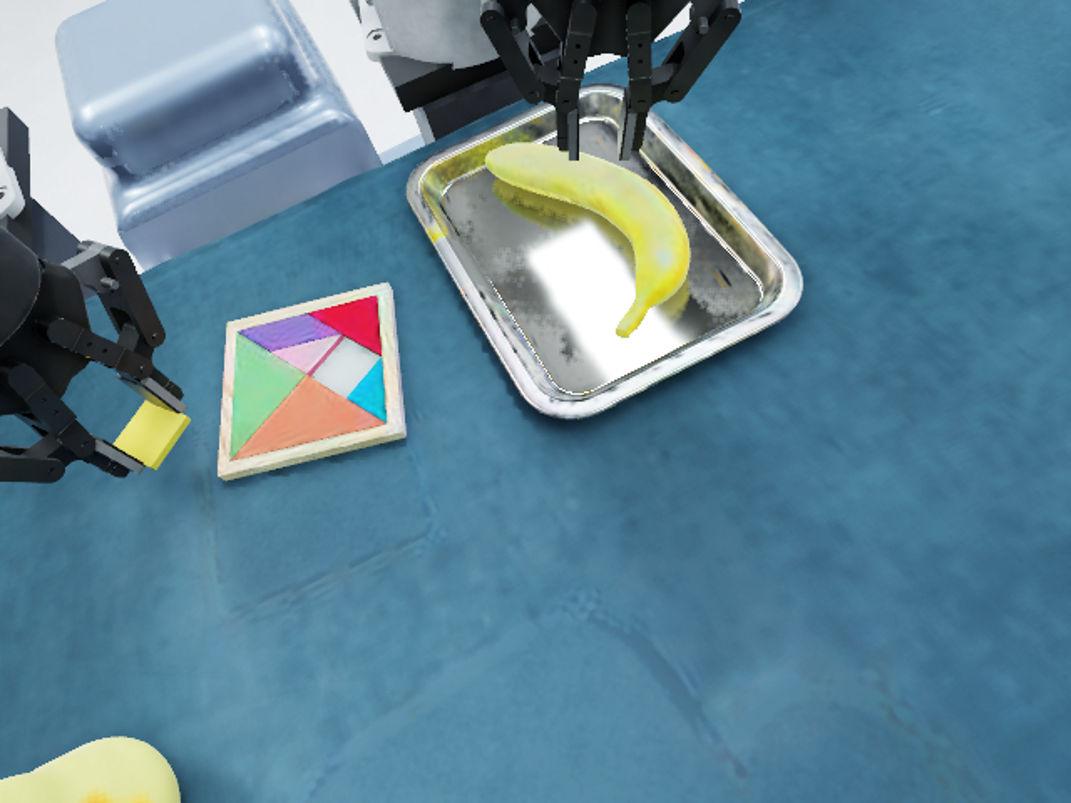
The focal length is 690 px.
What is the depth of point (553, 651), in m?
0.35
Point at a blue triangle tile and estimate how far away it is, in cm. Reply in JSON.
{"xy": [375, 385], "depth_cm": 44.0}
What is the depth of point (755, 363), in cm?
41.2
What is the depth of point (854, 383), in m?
0.40
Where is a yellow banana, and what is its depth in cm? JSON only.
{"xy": [613, 183], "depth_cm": 45.1}
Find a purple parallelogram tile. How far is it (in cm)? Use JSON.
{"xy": [288, 328], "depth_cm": 47.5}
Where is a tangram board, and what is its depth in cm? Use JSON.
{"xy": [347, 365], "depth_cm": 45.8}
